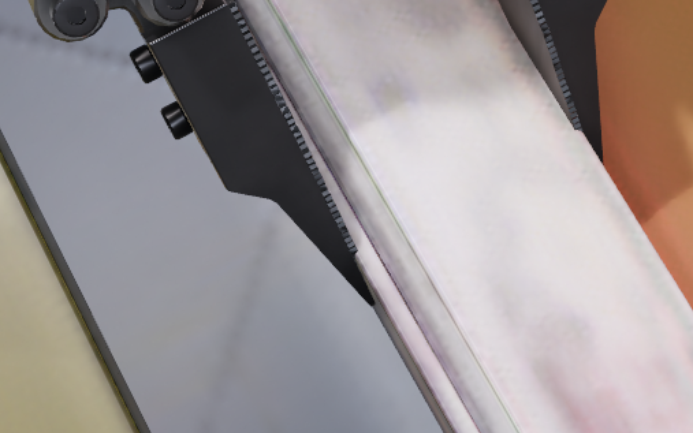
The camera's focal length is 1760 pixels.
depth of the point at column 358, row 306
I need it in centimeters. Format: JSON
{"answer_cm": 124.5}
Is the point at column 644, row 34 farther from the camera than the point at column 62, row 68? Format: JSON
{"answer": false}
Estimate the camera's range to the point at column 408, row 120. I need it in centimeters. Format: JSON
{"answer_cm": 27.3}
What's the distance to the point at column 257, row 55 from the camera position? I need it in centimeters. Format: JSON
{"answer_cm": 24.6}
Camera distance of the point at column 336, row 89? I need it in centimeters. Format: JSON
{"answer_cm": 27.5}
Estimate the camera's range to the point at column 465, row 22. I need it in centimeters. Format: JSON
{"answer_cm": 27.7}
